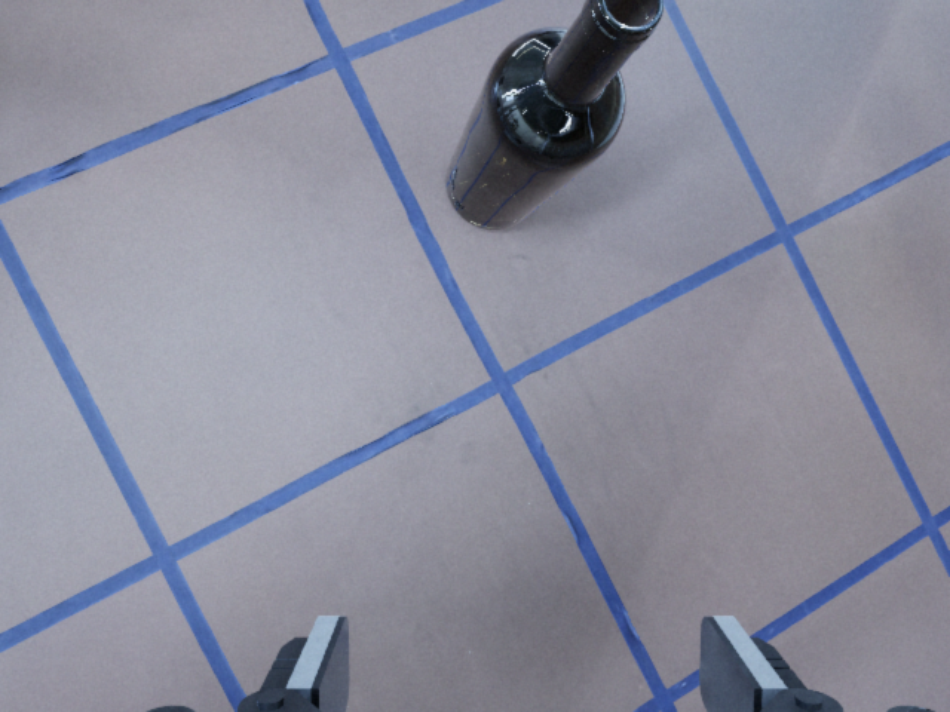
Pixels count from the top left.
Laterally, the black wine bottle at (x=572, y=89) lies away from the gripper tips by 3.1 centimetres to the right.
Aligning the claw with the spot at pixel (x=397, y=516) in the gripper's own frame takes 6.2 centimetres to the left and 6.6 centimetres down.
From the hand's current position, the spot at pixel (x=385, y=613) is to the left.
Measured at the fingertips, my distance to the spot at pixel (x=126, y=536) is 36.8 centimetres.
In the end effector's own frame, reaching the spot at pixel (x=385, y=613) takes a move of 6.9 centimetres to the left, 12.6 centimetres down and 30.4 centimetres forward.
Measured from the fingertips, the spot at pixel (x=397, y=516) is 33.0 centimetres away.
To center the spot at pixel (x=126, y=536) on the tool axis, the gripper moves 22.3 centimetres to the left and 6.8 centimetres down.
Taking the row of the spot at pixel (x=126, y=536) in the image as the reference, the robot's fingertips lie below it.
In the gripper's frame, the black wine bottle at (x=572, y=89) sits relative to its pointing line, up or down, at 17.3 centimetres up.
